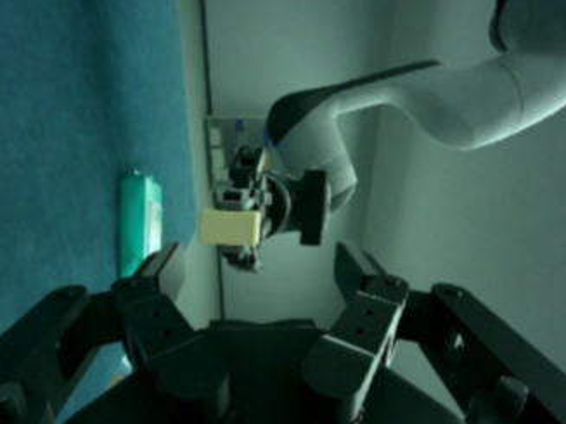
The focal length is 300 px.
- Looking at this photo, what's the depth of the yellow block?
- The yellow block lies at roughly 0.208 m from the camera.
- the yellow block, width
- The yellow block is approximately 0.024 m in width.
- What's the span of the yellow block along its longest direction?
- The longest measurement of the yellow block is around 0.043 m.
